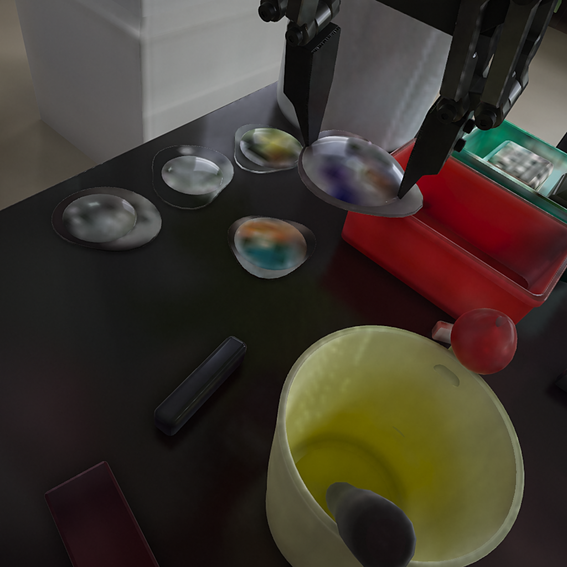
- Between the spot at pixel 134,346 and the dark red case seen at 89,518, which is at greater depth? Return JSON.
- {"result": "spot at pixel 134,346"}
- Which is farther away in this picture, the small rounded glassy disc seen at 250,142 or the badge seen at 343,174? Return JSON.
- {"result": "small rounded glassy disc"}
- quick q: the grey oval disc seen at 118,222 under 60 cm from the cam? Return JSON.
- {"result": true}
